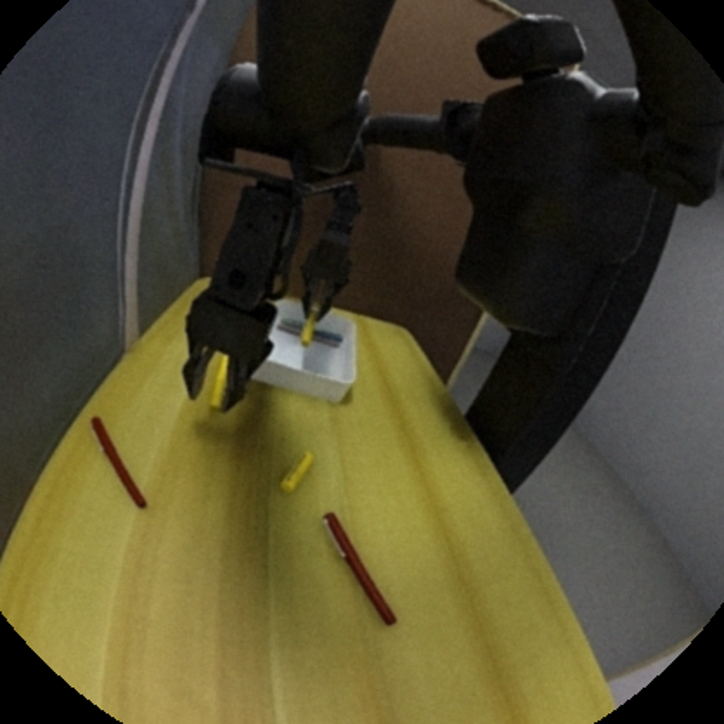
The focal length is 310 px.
- depth of the spot at (196, 303): 24.8 cm
- camera range to the spot at (662, 206): 30.5 cm
- the dark red fountain pen at (366, 577) distance from viewpoint: 25.3 cm
- the spot at (109, 264) camera depth: 32.2 cm
